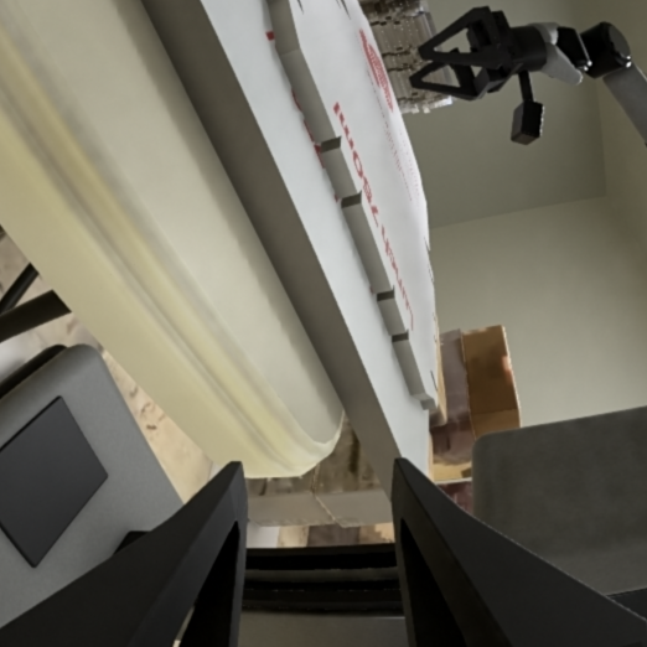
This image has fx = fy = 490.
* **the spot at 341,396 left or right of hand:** right
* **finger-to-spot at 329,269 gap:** 10 cm
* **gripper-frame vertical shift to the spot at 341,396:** down: 4 cm
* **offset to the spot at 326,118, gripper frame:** right: 0 cm, up: 8 cm, forward: 13 cm
